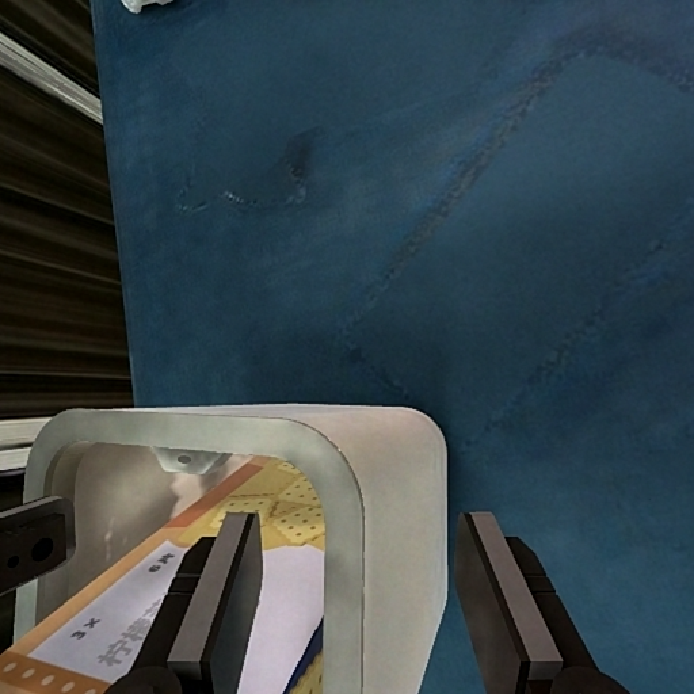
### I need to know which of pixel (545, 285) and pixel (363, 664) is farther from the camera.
pixel (545, 285)

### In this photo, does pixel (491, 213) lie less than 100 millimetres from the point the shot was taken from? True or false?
False

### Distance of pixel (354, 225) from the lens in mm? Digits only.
312

